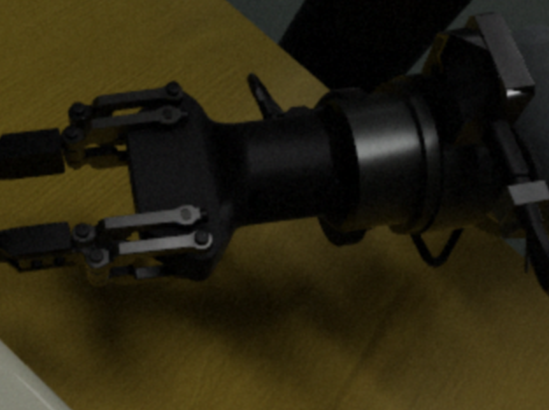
**Question:** I'd like the distance from the camera to point (451, 46). Use mm. Just the number.
**Answer:** 309

**Question:** From where this photo was taken, how far away is point (393, 209), in mm? Just the number.
**Answer:** 315

**Question:** what is distance of point (255, 158) to the camera
Use mm. Just the number.
**Answer:** 306

**Question:** How far does point (399, 141) lie from the point of view of this shot, in mm? Just the number.
**Answer:** 306

**Question:** 350 millimeters — is point (306, 48) closer than that to the camera? (yes/no)
**Answer:** No.

